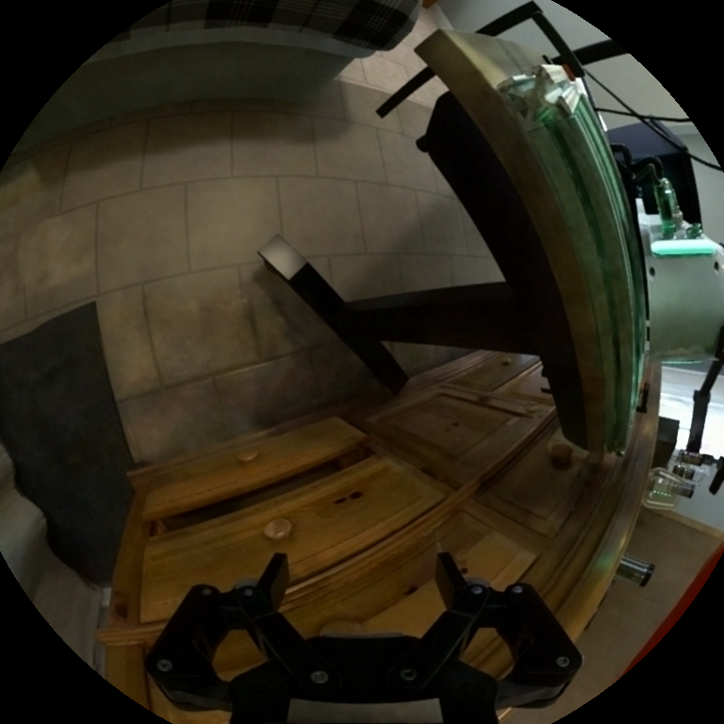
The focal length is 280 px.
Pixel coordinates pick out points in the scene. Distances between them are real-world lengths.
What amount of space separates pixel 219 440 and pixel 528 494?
80.2cm

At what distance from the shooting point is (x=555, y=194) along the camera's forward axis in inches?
5.66

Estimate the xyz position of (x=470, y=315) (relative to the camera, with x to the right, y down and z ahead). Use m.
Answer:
(0.143, -0.061, 0.348)

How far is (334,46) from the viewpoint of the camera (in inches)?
15.63

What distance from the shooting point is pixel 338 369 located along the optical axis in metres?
0.935

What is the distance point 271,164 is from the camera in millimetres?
721

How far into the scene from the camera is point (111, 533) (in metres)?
0.548

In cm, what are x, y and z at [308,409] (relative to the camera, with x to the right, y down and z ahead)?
(-17.3, 15.5, 89.6)

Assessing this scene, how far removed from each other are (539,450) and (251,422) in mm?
773

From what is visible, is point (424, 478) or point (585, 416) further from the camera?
point (424, 478)

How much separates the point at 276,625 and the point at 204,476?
56.5 cm

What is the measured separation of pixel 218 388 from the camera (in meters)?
0.741

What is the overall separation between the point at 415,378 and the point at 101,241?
1.134m

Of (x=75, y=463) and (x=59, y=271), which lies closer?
(x=59, y=271)

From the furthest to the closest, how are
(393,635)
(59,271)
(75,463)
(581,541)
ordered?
1. (75,463)
2. (59,271)
3. (581,541)
4. (393,635)

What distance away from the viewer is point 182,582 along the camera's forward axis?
0.867 feet

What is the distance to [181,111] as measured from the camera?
0.519m

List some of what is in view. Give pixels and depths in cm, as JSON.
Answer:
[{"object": "wooden furniture", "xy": [505, 365], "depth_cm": 102.3}]
